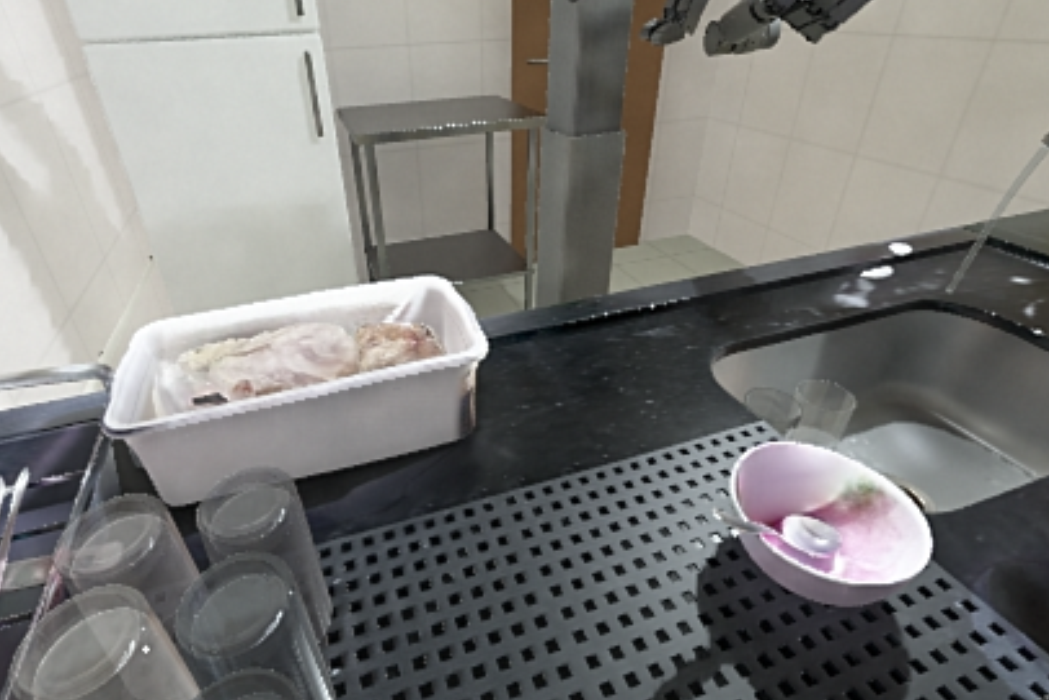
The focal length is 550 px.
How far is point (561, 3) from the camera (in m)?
1.04
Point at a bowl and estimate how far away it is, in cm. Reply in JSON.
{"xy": [874, 533], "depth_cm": 41.8}
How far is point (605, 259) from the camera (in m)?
1.28
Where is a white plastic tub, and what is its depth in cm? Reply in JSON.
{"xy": [277, 430], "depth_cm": 47.9}
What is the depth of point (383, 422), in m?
0.51
